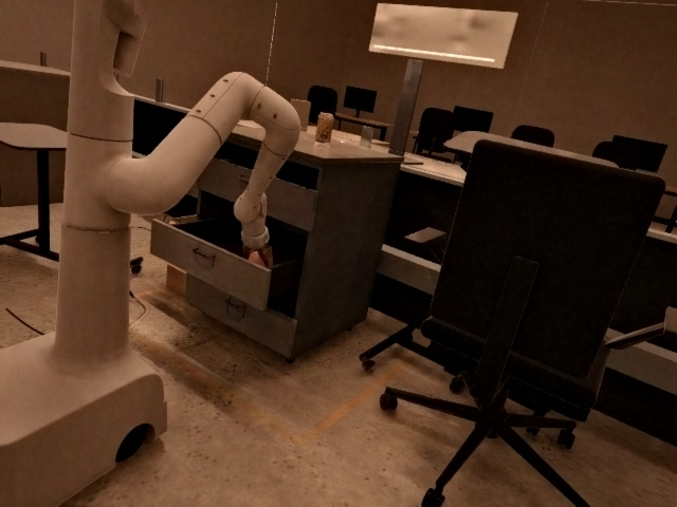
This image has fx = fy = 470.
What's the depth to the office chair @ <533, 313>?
Around 3.8 feet.

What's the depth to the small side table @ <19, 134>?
Around 6.7 feet.

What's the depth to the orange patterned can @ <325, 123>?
Around 6.4 feet.

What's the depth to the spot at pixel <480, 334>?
Around 4.1 feet.

